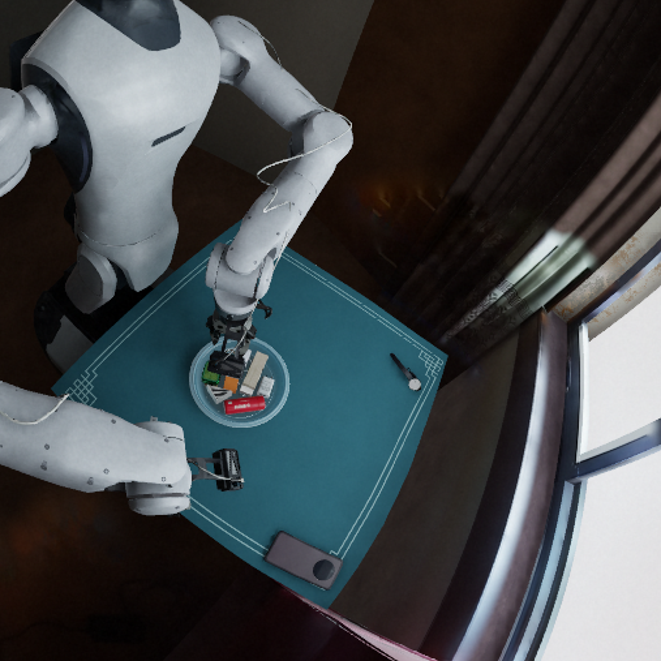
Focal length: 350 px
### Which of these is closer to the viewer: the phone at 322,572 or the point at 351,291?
It looks like the phone at 322,572 is nearer.

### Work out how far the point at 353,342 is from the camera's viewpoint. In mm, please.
969 mm, roughly.

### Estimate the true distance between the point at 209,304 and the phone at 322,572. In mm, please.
Best guess: 712 mm.

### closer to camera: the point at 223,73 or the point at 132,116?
The point at 132,116 is closer to the camera.

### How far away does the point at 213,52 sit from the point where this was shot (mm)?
That's 413 mm.

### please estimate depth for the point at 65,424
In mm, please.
252 mm.

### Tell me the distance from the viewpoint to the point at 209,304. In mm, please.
890 mm, roughly.

